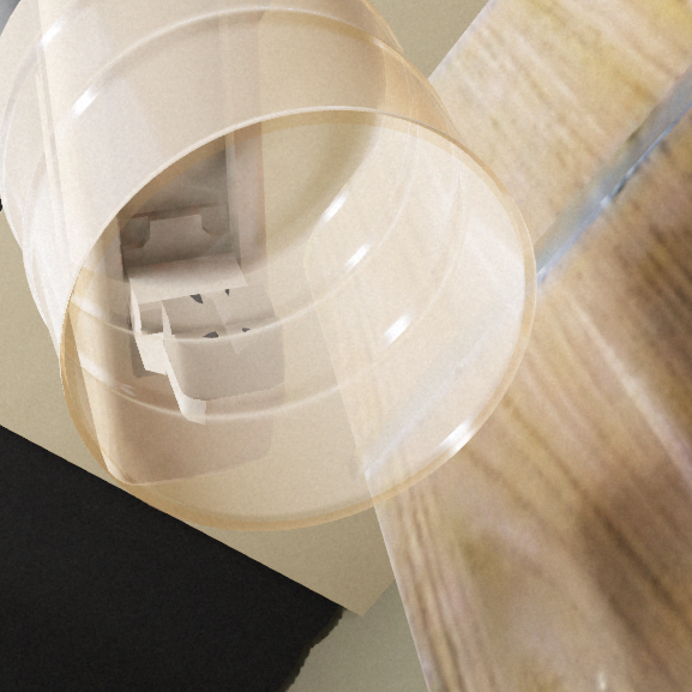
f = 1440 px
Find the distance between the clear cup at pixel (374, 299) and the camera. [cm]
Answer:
22.4 centimetres
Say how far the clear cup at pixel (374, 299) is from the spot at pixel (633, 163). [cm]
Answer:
30.7 centimetres
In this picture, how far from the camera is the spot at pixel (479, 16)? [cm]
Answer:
70.1 centimetres
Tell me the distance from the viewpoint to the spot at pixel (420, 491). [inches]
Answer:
20.4 inches
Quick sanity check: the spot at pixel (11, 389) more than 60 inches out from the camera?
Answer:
Yes
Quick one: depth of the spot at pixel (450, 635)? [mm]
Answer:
457 millimetres
